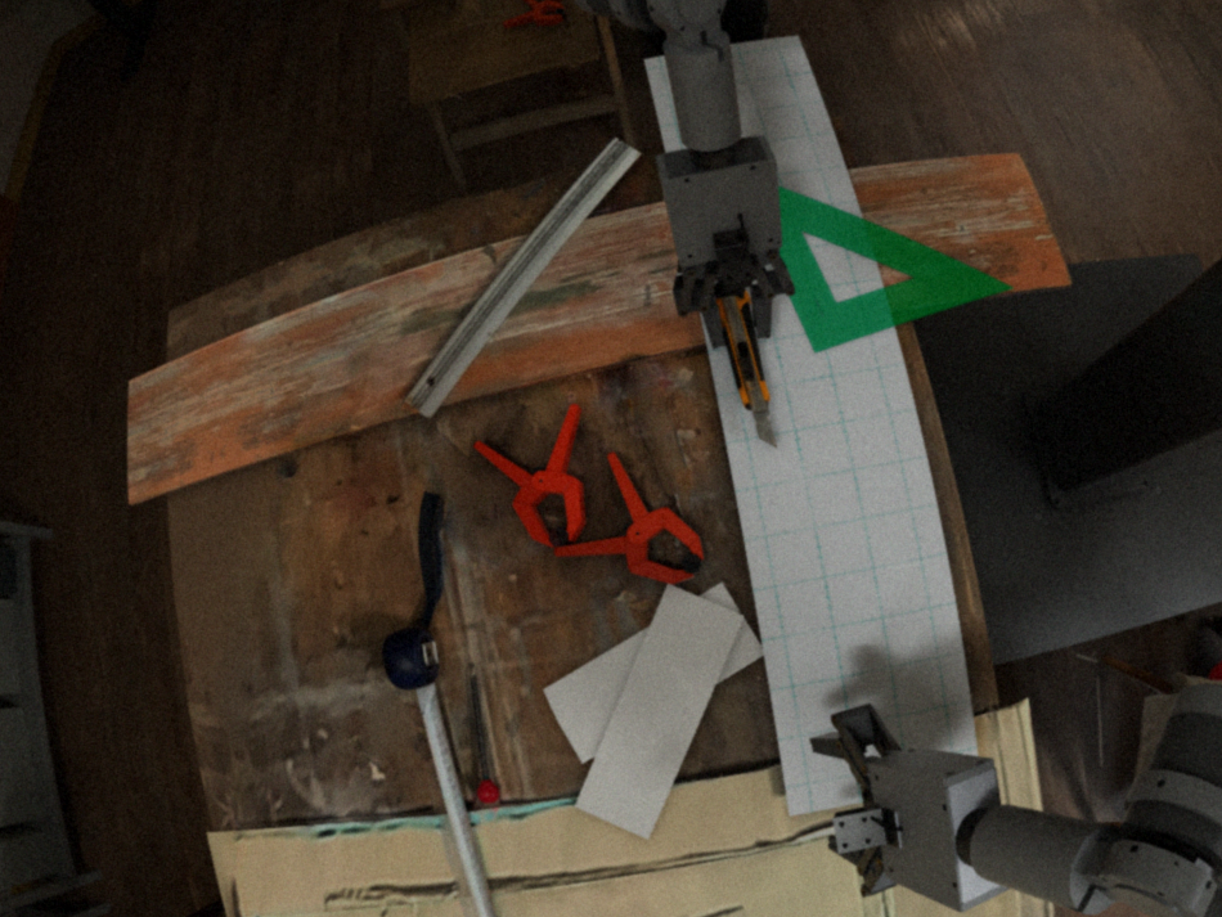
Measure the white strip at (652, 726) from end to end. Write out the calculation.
Real size ≈ 24.7 cm
Opposite edges: (612, 823), (706, 599)
Size in pixels = sqrt((706 - 612)^2 + (823 - 599)^2) = 243 px
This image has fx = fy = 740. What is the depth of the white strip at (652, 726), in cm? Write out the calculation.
Distance from the camera = focal length * real size / size in pixels = 740 * 24.7 / 243 = 75.2 cm
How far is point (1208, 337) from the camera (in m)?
0.525
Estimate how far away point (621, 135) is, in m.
1.541
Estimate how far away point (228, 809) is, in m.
0.771
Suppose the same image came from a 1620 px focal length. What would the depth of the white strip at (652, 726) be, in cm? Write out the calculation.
Distance from the camera = focal length * real size / size in pixels = 1620 * 24.7 / 243 = 164.7 cm
